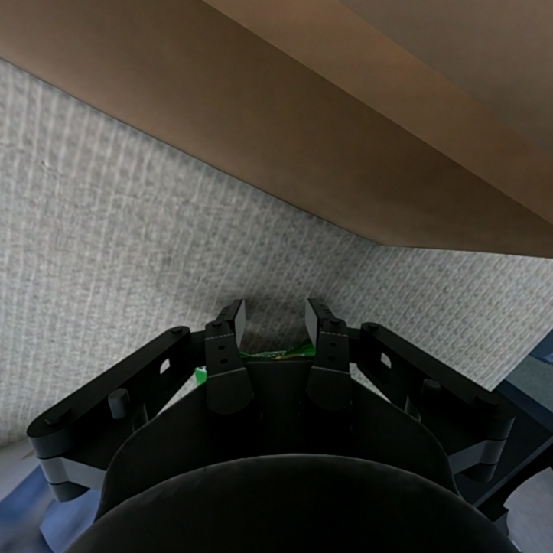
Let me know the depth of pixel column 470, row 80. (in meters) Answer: 0.032
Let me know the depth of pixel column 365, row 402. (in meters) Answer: 0.061
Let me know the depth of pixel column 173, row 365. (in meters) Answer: 0.101
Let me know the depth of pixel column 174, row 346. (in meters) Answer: 0.092
